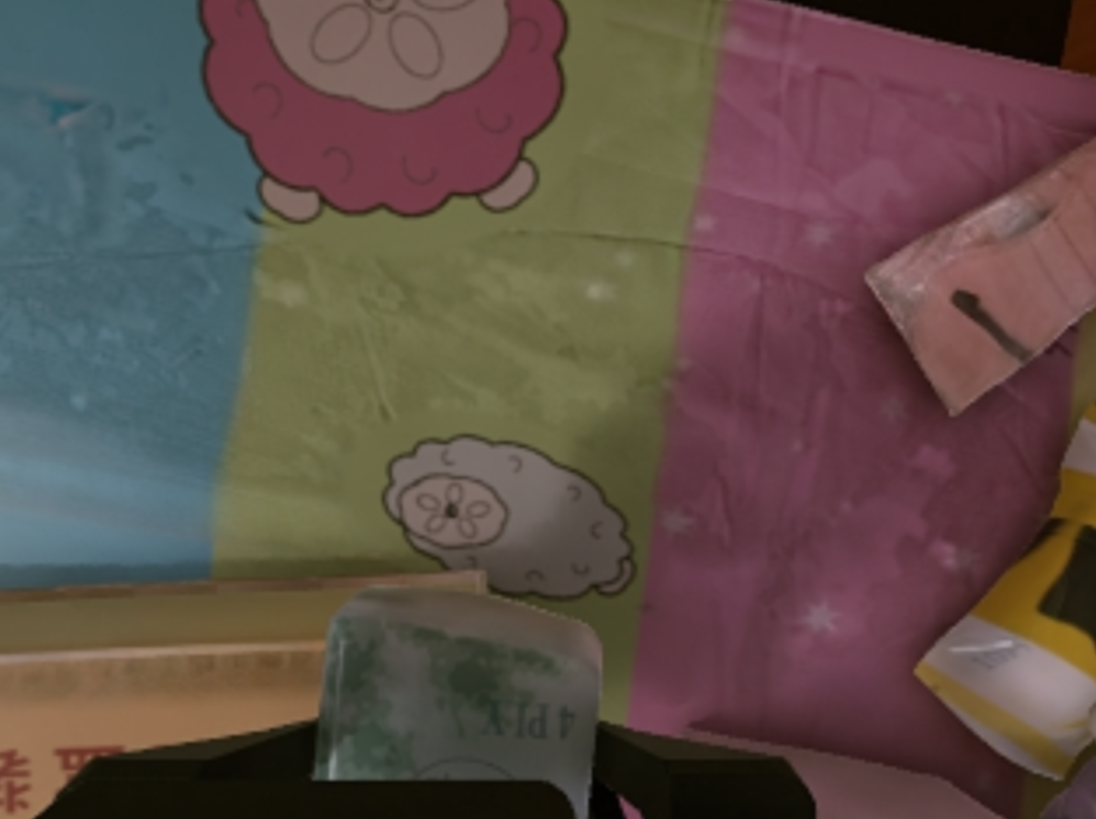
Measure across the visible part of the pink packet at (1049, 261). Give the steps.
Real size ≈ 4.3 cm
Opposite edges: (1006, 193), (1083, 314)
Apparent size = √((1083 - 1006)² + (314 - 193)²) = 143 px
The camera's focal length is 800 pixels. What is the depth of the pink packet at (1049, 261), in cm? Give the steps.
Depth = focal length · real size / apparent size = 800 · 4.3 / 143 = 24.1 cm
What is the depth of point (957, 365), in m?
0.237
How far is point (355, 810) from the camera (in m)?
0.104
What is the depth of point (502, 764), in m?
0.155
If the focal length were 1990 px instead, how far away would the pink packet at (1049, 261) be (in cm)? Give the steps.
Depth = focal length · real size / apparent size = 1990 · 4.3 / 143 = 59.8 cm
